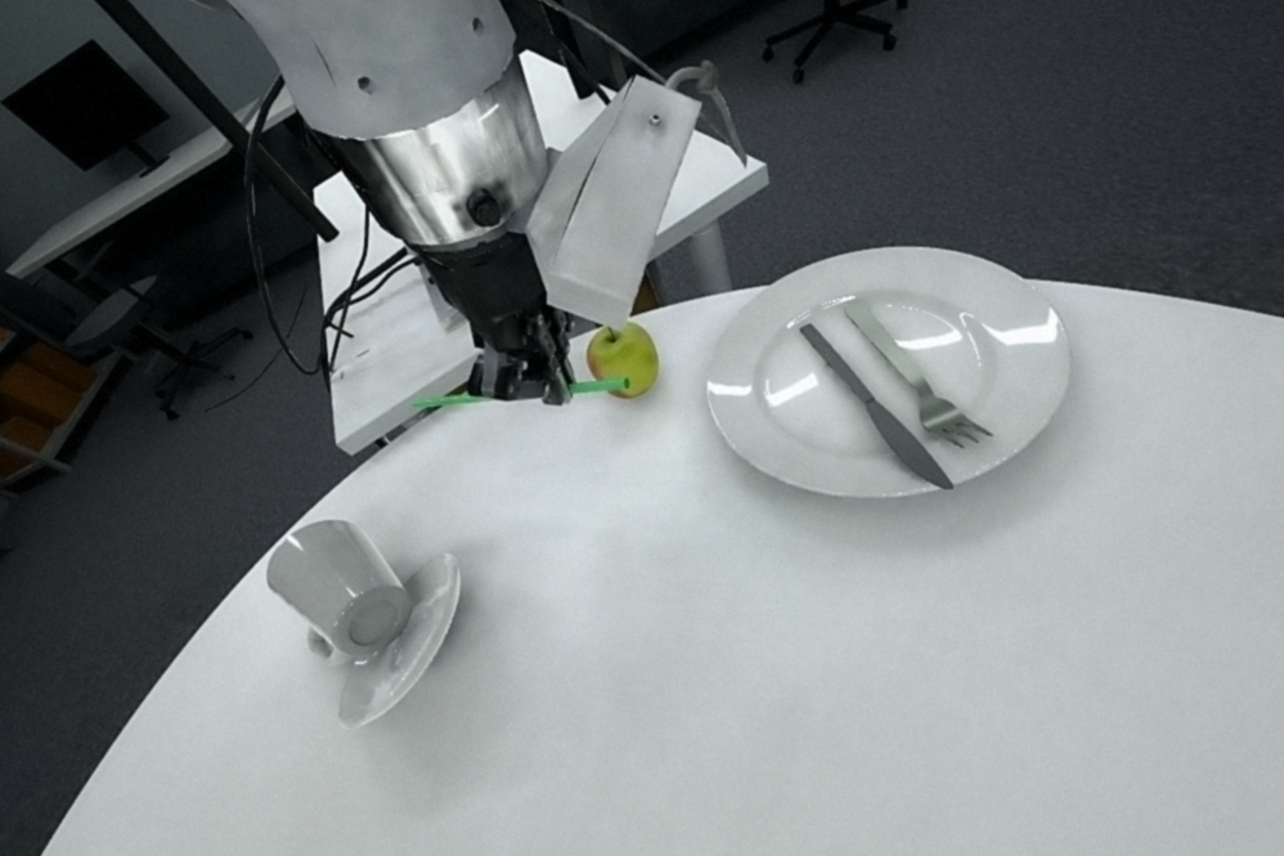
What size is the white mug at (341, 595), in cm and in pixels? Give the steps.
Actual span ~ 12.9 cm
Endpoints: (297, 530), (379, 651)
Span in the image = sqrt((379 - 297)**2 + (651 - 530)**2) = 146 px
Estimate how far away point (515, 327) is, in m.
0.29
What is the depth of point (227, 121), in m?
0.78
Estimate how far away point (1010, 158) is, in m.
1.52
